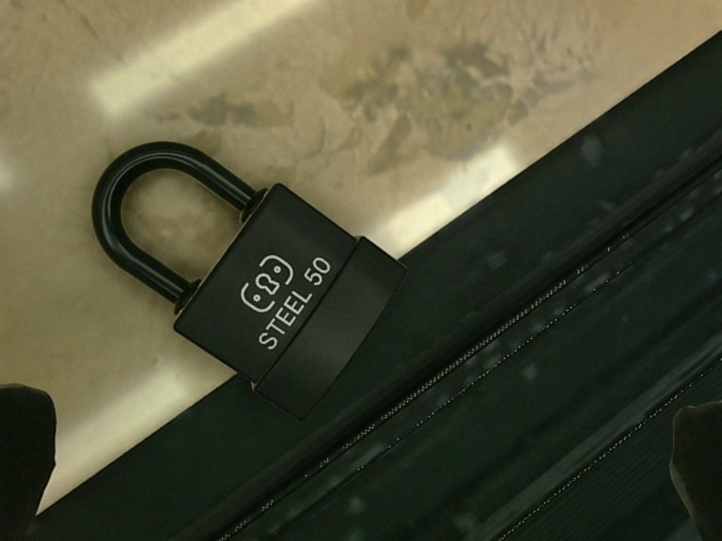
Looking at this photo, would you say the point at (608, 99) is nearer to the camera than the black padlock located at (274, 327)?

No

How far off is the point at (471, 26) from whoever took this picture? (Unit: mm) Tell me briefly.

Approximately 221 mm.

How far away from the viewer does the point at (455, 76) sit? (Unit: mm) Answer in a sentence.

It's 221 mm away.

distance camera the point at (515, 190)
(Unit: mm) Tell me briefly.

About 244 mm.

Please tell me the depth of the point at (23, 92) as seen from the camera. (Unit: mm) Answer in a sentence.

The depth is 189 mm.

